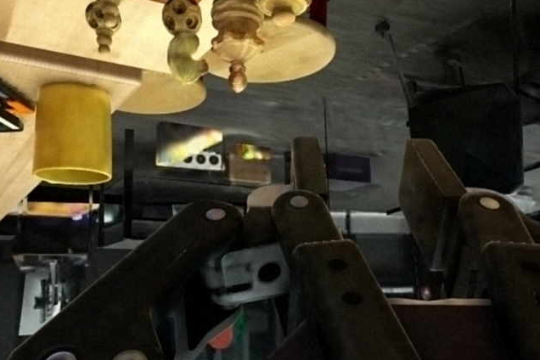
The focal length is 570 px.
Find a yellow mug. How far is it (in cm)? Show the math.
Location: (84, 126)
Edge pixels: (35, 132), (111, 132)
Apparent size = 111 − 35 = 76 px
Real size ≈ 8.3 cm
Distance from the camera = focal length × real size / apparent size = 570 × 8.3 / 76 = 62.2 cm
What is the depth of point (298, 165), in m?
0.146
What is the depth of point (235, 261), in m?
0.118
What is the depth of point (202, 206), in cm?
12.1
